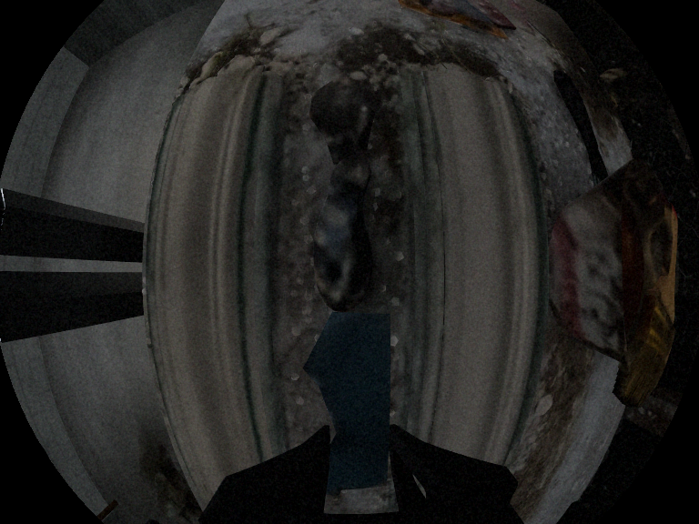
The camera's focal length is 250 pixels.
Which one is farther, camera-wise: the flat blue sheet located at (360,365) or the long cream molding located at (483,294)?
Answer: long cream molding
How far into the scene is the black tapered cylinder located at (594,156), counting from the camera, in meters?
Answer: 0.156
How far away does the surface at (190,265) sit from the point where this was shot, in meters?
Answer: 0.146
